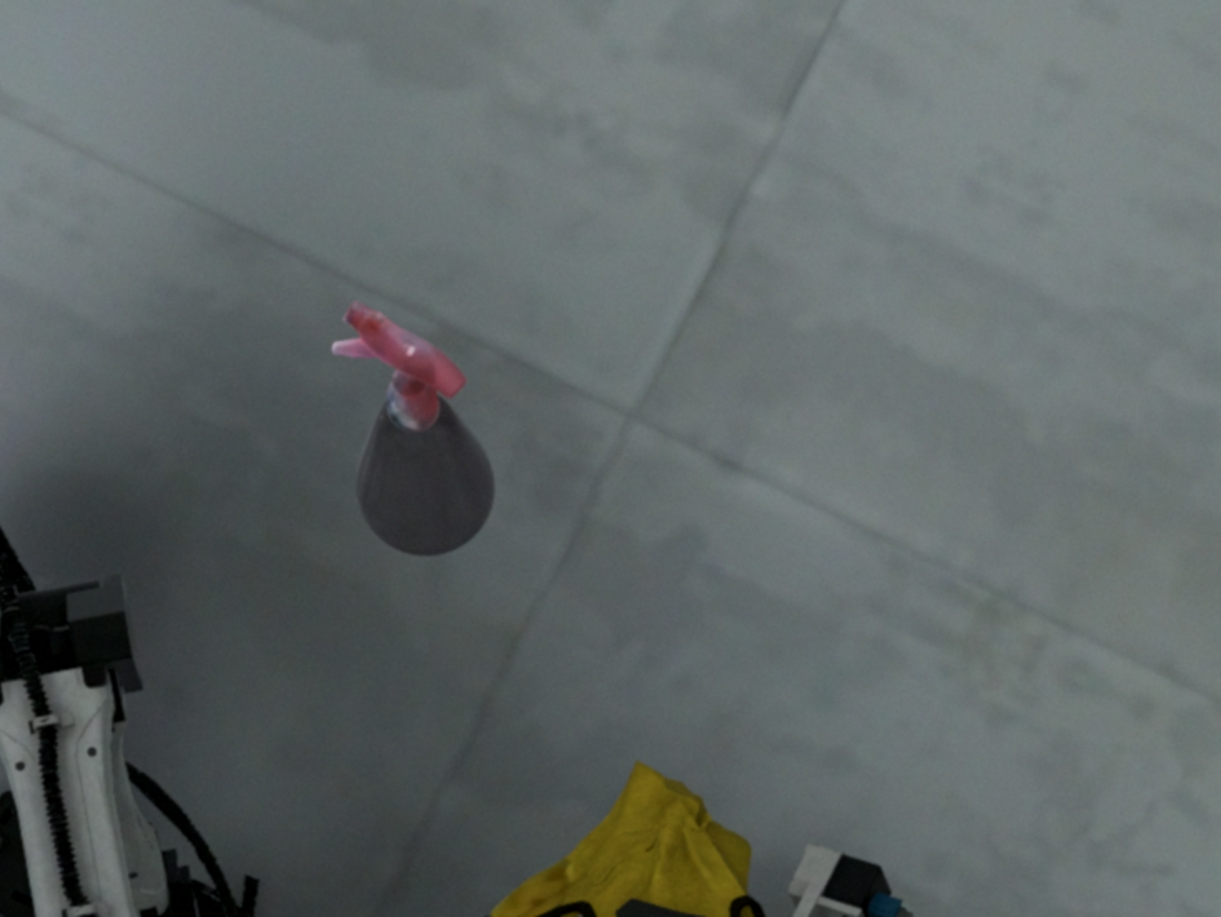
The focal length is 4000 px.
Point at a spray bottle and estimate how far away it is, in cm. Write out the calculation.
Pixel: (410, 515)
Edge pixels: (356, 487), (492, 466)
Size in pixels = √((492 − 356)² + (487 − 466)²) = 138 px
Actual size ≈ 8.5 cm
Distance = focal length × actual size ÷ size in pixels = 4000 × 8.5 ÷ 138 = 246.4 cm
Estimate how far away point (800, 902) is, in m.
2.17
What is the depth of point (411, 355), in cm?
230.3
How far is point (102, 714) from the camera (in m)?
2.00
